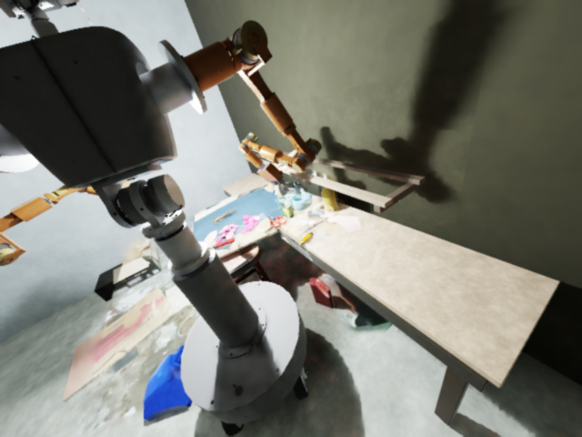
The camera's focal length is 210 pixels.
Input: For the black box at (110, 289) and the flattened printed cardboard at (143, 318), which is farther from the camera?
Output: Out of the black box at (110, 289) and the flattened printed cardboard at (143, 318), the one further from the camera is the black box.
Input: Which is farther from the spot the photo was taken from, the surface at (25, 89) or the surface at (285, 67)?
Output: Of the surface at (25, 89) and the surface at (285, 67), the one with the larger depth is the surface at (285, 67).
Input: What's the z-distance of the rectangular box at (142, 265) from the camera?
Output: Measured from the camera, the rectangular box at (142, 265) is 198.6 centimeters away.
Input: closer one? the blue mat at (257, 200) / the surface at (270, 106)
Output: Comparing how far the blue mat at (257, 200) and the surface at (270, 106) are from the camera, the nearer is the surface at (270, 106).
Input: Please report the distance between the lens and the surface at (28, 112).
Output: The surface at (28, 112) appears at a camera distance of 42.1 centimeters.
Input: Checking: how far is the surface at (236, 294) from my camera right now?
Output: The distance between the lens and the surface at (236, 294) is 80.2 centimeters.
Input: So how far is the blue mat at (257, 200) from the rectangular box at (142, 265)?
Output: The direct distance between the blue mat at (257, 200) and the rectangular box at (142, 265) works out to 135.0 centimeters.
